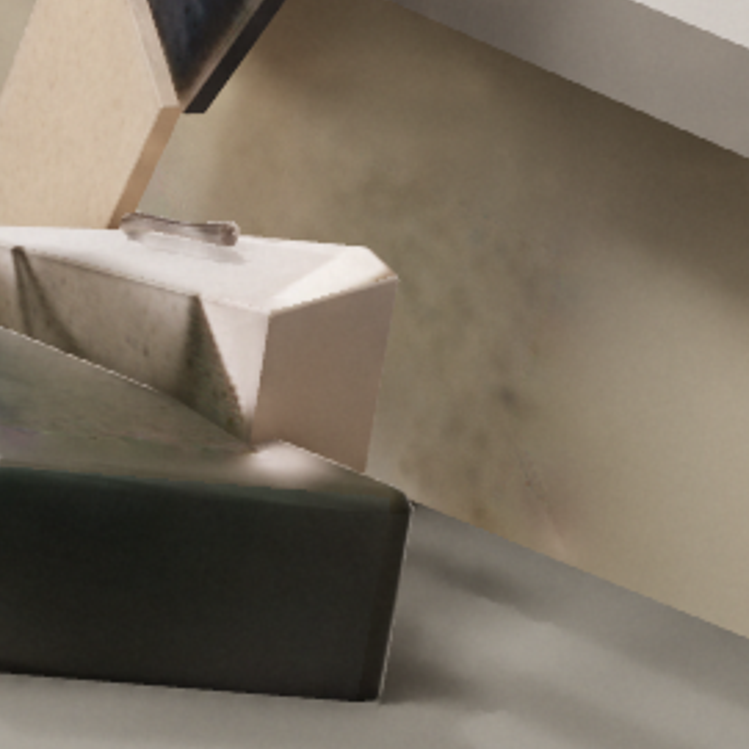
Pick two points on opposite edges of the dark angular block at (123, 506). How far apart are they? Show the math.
True size ~ 15.6 cm
Edges: (104, 682), (137, 381)
Size in pixels = sqrt((137 - 104)**2 + (682 - 381)**2) = 303 px
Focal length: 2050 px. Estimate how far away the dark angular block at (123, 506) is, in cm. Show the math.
Depth = focal length * true size / size in pixels = 2050 * 15.6 / 303 = 105.5 cm
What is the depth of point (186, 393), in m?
1.043
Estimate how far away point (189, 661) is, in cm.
99.3
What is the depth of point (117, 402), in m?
1.035
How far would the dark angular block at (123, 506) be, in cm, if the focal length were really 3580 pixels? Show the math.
Depth = focal length * true size / size in pixels = 3580 * 15.6 / 303 = 184.3 cm
